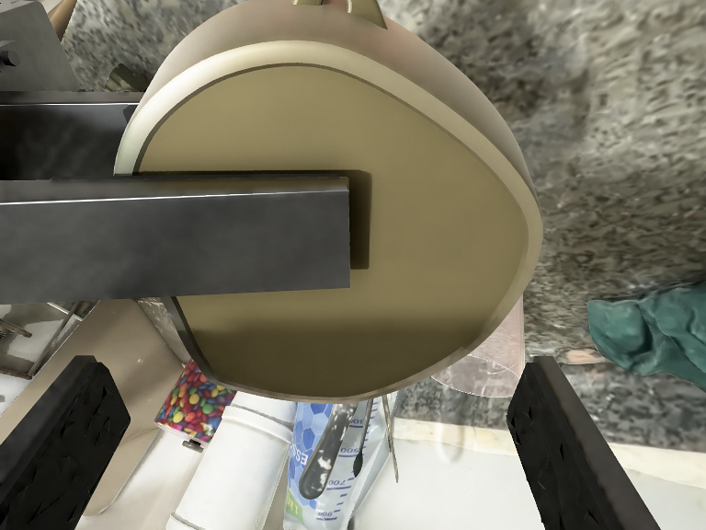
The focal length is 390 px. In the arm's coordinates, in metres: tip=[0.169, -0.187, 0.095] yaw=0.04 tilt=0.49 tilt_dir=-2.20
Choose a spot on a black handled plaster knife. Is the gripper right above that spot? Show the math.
Black handled plaster knife: at (326, 456)
Where the gripper would land: (337, 336)
Gap right in the image ≈ -0.030 m
Gap up in the image ≈ -0.344 m
Image right, in the arm's axes = (cos(yaw), sin(yaw)) = (cos(0.04), sin(0.04)) = (0.999, 0.040)
Image up, in the arm's axes = (-sin(yaw), cos(yaw)) = (-0.040, 0.999)
Move = gap right * image right + gap up * image up = -0.030 * (0.999, 0.040) + (-0.344) * (-0.040, 0.999) = (-0.016, -0.345) m
Goal = tip + move = (0.169, -0.187) + (-0.016, -0.345) = (0.153, -0.532) m
Length of the move = sqrt((-0.016)^2 + (-0.345)^2) = 0.345 m
Lined up (within 0.02 m)? 0.345 >= 0.02, so no
